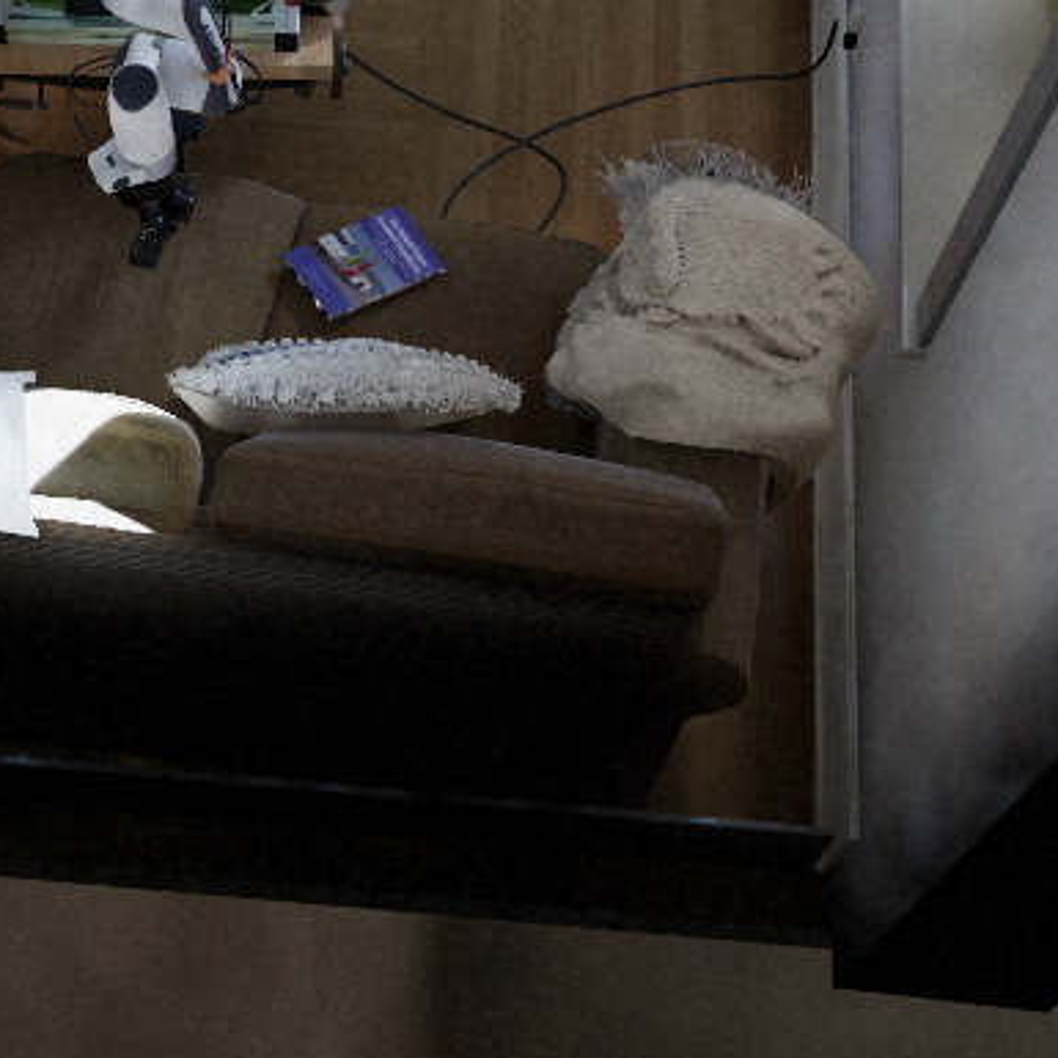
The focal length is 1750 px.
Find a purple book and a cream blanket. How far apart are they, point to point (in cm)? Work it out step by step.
Purple book: pixel (366, 262), depth ≈ 294.1 cm
Cream blanket: pixel (713, 361), depth ≈ 254.7 cm
Gap across the image ≈ 56.0 cm
Depth gap = 294.1 - 254.7 = 39.4 cm
Distance = sqrt(gap across the image^2 + depth gap^2) = sqrt(56.0^2 + 39.4^2) = 68.5 cm
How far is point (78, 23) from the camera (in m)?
2.788
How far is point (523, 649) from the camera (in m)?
2.438
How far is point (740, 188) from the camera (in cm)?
272.2
